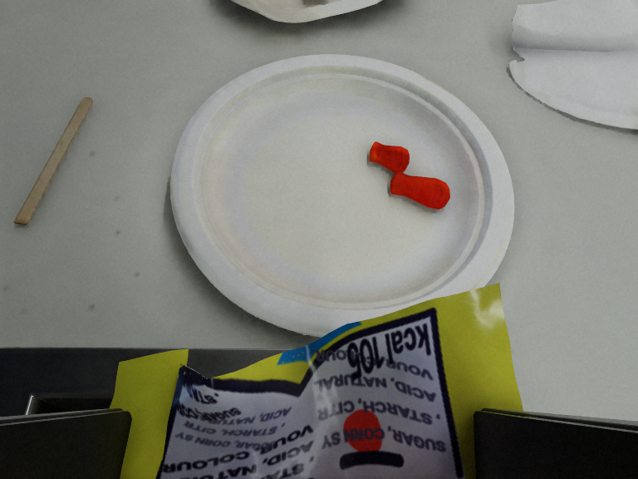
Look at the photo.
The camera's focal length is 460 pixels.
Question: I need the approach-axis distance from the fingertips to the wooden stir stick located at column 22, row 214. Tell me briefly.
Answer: 0.124 metres from the fingertips.

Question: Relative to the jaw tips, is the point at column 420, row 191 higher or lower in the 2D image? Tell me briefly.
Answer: The point at column 420, row 191 is higher in the 2D image.

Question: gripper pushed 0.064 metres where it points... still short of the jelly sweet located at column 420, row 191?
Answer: yes

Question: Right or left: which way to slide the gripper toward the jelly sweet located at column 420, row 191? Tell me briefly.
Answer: right

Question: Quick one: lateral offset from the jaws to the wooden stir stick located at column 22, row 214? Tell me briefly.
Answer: Looks like 0.125 metres to the left.

